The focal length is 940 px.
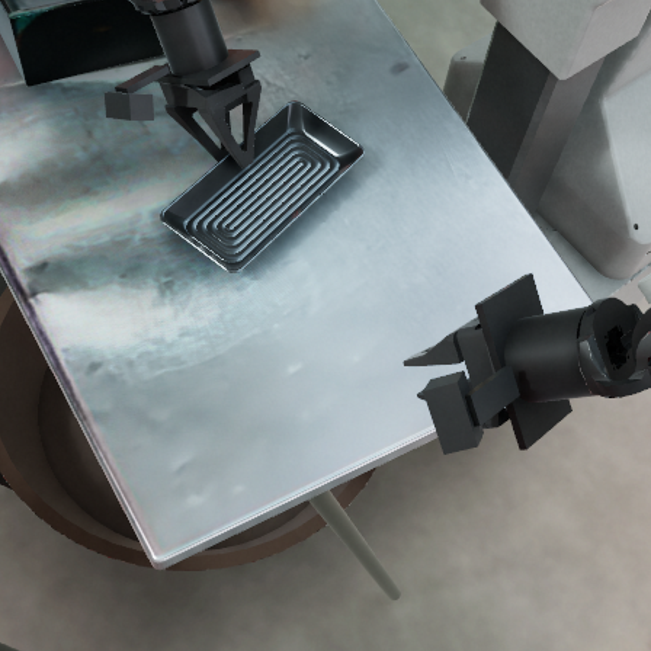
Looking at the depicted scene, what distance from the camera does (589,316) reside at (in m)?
0.580

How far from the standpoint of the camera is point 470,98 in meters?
1.712

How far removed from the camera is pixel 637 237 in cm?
155.5

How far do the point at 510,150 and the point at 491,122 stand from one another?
0.160ft

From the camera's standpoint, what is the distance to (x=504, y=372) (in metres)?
0.586

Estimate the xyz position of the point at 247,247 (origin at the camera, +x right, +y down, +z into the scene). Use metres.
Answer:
(-0.075, -0.072, 0.965)

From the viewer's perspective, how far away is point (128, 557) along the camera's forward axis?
113.3 cm

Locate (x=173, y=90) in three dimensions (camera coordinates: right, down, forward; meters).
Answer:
(-0.142, -0.217, 0.962)

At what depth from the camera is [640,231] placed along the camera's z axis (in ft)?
5.111

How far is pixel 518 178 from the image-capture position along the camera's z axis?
1.484 meters

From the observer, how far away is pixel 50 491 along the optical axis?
4.000ft

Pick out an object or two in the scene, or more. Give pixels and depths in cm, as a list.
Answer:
- black rectangular tray (231,198): 99.4 cm
